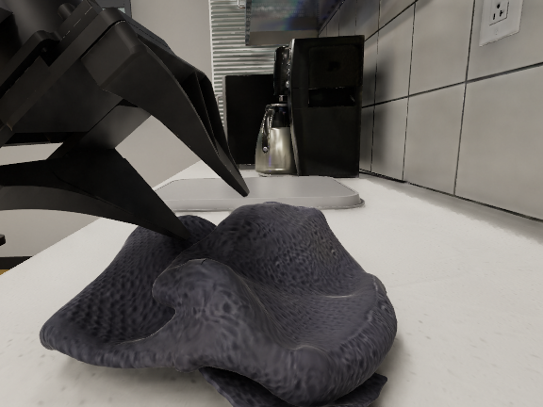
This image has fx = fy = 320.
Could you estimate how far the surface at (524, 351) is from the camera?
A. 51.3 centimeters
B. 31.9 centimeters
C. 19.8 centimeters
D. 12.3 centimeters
C. 19.8 centimeters

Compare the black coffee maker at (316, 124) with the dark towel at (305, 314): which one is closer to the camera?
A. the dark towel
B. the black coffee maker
A. the dark towel

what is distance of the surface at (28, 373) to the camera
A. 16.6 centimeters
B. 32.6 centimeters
A. 16.6 centimeters

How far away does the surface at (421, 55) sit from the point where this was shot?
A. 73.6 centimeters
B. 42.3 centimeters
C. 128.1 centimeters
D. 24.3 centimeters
A. 73.6 centimeters

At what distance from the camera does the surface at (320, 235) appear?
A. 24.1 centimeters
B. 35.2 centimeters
A. 24.1 centimeters

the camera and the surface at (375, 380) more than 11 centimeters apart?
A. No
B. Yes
B. Yes

